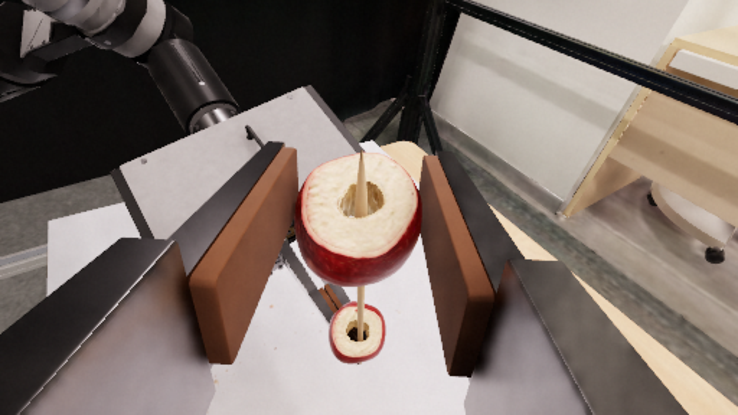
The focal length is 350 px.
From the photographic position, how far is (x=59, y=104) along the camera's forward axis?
47.06 inches

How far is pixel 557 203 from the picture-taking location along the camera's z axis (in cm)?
150.4

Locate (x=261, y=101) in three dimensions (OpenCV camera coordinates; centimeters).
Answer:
(-48.4, -47.7, 158.2)

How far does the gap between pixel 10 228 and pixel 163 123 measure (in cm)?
60.9

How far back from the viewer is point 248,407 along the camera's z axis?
316 mm

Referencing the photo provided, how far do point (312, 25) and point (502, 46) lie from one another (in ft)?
2.68

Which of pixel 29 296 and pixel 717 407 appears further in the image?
pixel 29 296

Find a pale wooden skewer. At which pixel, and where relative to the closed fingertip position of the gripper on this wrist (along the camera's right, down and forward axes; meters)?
(362, 211), offset (0.001, 0.007, -0.012)

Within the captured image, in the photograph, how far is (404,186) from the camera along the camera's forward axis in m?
0.08

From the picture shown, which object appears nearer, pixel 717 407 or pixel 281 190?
pixel 281 190

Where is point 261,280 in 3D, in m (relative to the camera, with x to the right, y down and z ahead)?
(-0.018, 0.012, 0.058)

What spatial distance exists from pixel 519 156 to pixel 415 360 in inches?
56.32

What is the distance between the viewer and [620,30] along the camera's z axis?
1123mm

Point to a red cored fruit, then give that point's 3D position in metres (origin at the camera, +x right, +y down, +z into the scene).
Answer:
(317,232), at (-0.010, 0.005, 0.072)

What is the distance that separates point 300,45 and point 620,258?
1.57 metres

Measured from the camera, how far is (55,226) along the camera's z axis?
1.458 ft

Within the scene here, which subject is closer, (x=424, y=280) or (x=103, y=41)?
(x=103, y=41)

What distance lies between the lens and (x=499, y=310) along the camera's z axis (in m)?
0.04

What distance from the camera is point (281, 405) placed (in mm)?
320
